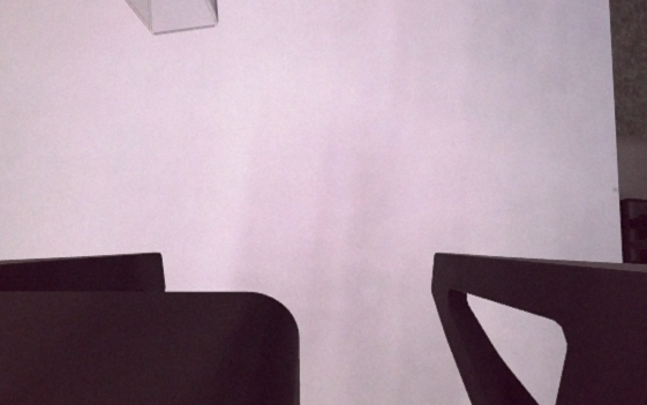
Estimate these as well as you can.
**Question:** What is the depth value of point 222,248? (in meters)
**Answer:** 0.262 m

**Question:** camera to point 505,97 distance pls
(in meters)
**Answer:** 0.278 m

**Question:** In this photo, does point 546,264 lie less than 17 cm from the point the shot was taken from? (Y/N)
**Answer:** Y

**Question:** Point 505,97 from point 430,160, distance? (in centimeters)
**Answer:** 7.6 cm

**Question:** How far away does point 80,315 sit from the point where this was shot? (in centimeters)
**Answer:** 3.9 cm

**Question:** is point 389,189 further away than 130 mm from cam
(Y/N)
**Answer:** Y

